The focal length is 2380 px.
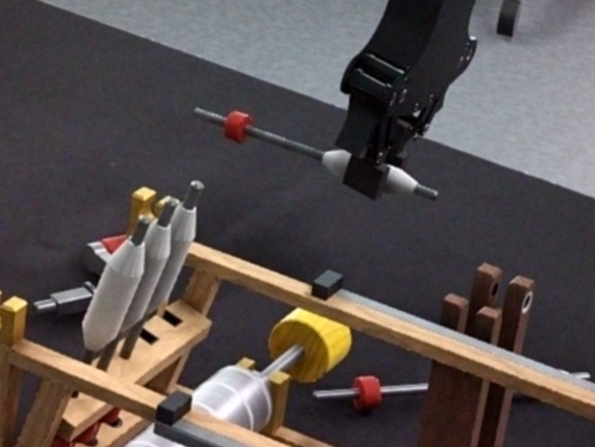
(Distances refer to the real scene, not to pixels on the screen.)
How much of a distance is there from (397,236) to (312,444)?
10.18 inches

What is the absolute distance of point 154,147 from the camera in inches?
48.80

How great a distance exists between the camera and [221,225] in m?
1.171

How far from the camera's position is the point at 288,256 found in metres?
1.151

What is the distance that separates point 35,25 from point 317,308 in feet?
1.624

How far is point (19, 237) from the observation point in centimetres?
113.2

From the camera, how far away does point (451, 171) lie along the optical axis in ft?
4.141

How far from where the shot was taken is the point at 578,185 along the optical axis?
302.7 cm

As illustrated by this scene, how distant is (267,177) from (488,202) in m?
0.116

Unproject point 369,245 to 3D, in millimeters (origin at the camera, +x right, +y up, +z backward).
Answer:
(36, -11, -1173)

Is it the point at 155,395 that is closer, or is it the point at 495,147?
the point at 155,395

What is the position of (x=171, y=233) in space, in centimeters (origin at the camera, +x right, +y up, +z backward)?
(-4.6, -0.4, -86.6)

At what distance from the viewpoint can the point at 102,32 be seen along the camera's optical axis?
1.365m

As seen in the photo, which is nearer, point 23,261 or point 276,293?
point 276,293

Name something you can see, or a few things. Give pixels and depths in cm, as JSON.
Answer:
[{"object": "spindle", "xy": [231, 126], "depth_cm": 115.1}]

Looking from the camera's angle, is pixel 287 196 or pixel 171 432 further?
pixel 287 196

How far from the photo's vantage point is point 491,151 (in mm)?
3086

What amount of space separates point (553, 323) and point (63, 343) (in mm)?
237
